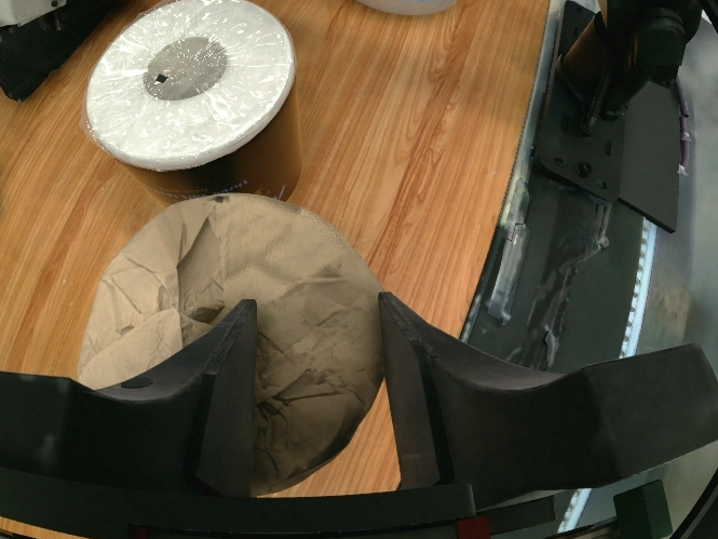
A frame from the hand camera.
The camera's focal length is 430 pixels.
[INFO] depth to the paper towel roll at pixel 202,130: 0.16 metres
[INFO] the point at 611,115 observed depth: 0.28 metres
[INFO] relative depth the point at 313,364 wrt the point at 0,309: -0.09 metres
